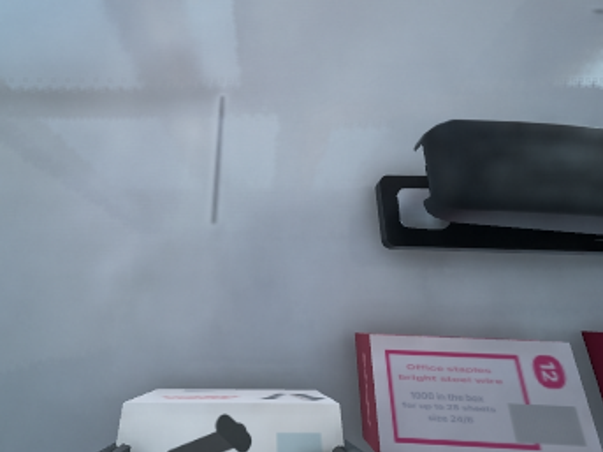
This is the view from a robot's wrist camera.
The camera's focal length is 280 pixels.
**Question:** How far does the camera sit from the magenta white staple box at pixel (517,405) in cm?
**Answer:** approx. 10.6 centimetres

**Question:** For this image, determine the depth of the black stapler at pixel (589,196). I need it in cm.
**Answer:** approx. 9.8 centimetres

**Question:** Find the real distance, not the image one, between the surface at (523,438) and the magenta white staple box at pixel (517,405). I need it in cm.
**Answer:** approx. 0.9 centimetres

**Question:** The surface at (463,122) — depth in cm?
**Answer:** approx. 9.9 centimetres

